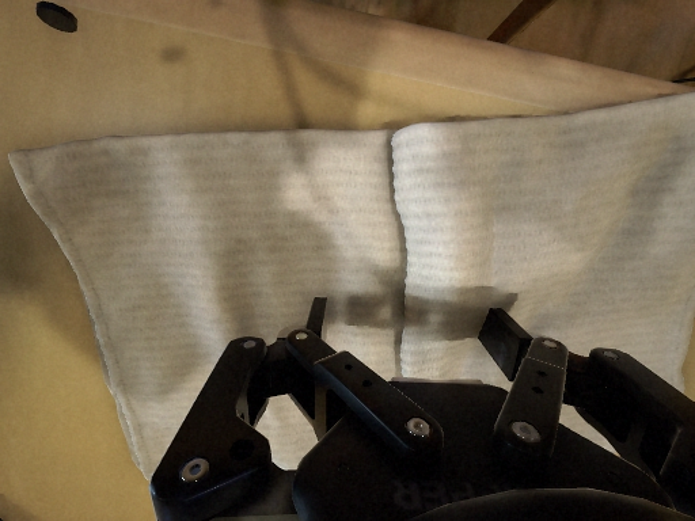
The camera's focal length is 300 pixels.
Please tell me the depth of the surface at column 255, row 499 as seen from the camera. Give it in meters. 0.066
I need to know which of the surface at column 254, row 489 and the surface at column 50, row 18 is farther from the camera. surface at column 50, row 18
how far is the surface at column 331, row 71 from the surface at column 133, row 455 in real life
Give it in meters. 0.260
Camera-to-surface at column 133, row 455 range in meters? 0.195
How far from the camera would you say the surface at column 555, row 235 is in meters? 0.138
